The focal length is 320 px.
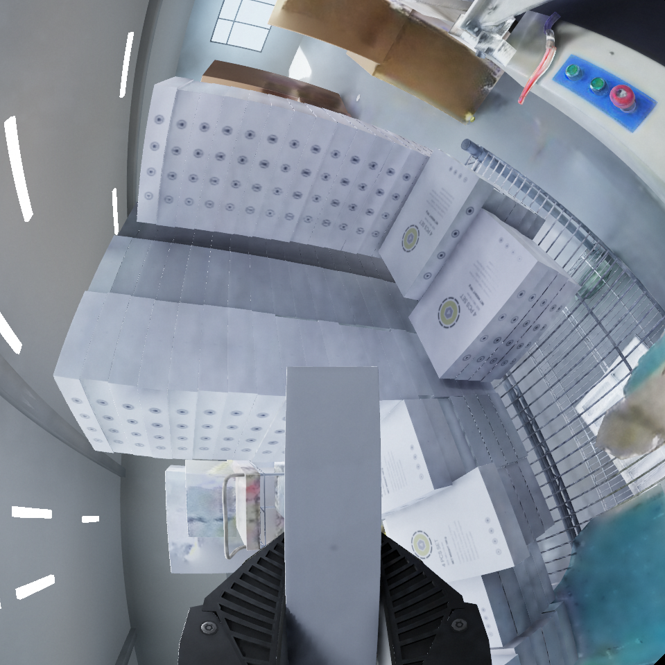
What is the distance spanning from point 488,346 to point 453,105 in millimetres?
1635

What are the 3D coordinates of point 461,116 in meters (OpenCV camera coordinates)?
(0.717, -1.182, 1.412)

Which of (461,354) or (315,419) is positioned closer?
(315,419)

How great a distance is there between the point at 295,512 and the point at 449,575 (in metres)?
0.330

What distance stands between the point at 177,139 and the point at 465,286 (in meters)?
0.396

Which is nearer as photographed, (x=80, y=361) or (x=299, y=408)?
(x=299, y=408)

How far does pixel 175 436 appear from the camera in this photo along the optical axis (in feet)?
1.110

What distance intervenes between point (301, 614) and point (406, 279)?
1.357 ft

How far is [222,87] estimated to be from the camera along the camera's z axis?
339 millimetres

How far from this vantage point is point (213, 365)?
301 mm

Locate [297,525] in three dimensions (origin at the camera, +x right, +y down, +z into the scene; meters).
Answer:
(-0.010, 0.057, 0.084)

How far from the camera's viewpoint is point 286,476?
89 mm

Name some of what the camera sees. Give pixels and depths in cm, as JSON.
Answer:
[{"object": "wire rack", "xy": [478, 150], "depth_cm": 51.2}]

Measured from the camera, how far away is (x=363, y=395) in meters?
0.098

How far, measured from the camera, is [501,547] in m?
0.235

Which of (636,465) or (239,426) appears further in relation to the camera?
(636,465)

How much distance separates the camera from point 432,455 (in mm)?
331

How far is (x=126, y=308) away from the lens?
296 mm
